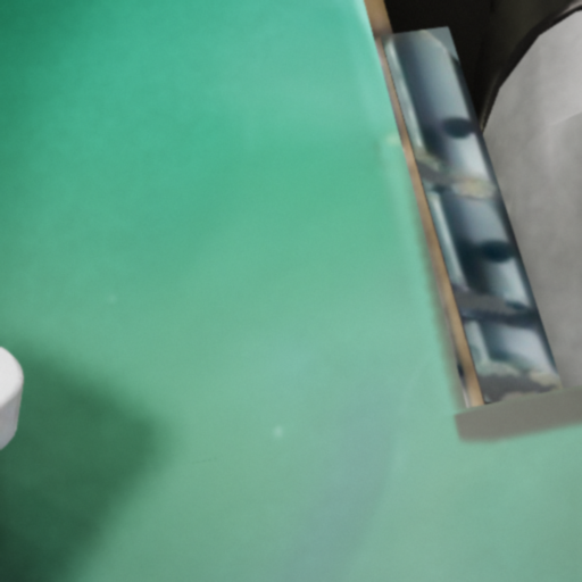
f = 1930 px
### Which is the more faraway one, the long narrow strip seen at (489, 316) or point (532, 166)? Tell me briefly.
I think point (532, 166).

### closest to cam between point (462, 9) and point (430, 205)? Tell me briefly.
Point (430, 205).

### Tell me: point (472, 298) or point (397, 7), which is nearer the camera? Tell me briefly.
point (472, 298)

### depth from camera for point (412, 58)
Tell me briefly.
Its depth is about 49.4 cm.

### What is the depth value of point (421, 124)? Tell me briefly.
48.5 cm from the camera.

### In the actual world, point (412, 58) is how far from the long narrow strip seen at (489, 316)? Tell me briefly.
roughly 7.6 cm

